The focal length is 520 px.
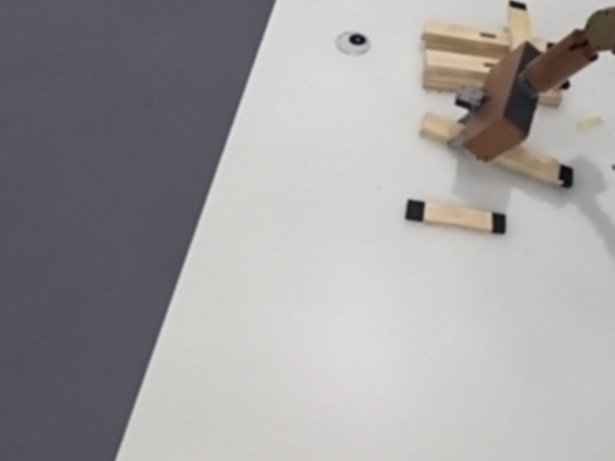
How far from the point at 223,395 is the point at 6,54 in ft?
5.47

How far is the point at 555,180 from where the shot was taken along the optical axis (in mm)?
696

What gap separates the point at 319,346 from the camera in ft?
2.07

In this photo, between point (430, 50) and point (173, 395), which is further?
point (430, 50)

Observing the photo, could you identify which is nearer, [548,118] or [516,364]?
[516,364]

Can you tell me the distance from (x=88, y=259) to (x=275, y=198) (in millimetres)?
949

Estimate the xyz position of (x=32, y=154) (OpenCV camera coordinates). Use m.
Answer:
(-0.728, -0.239, 1.682)

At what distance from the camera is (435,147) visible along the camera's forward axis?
0.75m

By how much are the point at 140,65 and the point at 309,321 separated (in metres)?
1.46

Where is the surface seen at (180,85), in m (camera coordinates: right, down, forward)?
(-0.392, -0.483, 1.790)

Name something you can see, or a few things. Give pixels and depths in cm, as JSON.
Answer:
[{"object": "wooden leg", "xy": [531, 166], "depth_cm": 69.9}, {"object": "wooden crossbar", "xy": [434, 210], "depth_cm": 68.7}]

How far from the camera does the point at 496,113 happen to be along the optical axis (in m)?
0.58

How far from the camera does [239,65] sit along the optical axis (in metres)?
1.83

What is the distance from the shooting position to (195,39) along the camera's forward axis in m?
1.89

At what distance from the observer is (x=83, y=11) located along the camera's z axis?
1948 millimetres

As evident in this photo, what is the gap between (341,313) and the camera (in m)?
0.65

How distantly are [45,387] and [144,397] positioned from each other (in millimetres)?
881

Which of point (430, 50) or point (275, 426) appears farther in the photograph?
point (430, 50)
